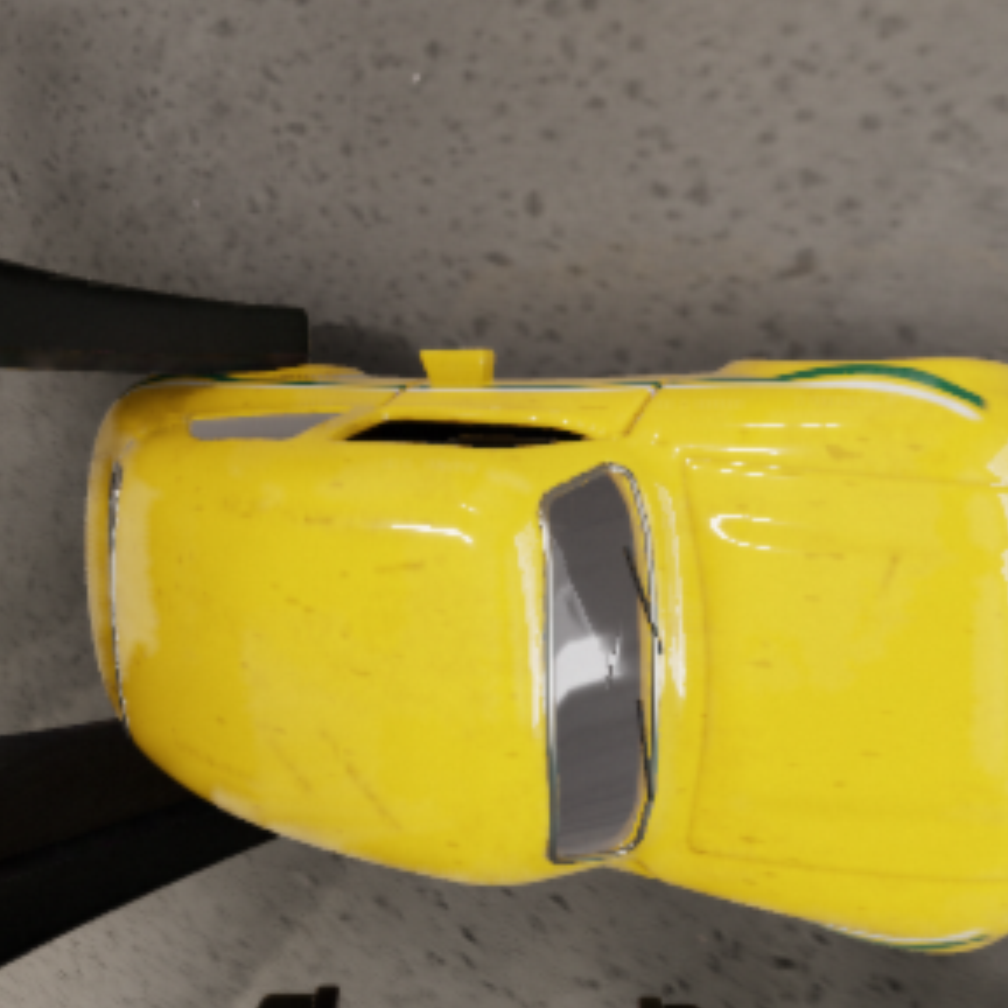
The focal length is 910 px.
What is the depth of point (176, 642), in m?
0.075
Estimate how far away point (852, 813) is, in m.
0.064
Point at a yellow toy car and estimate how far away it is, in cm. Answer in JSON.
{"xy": [362, 617], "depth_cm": 6.5}
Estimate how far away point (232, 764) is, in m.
0.072
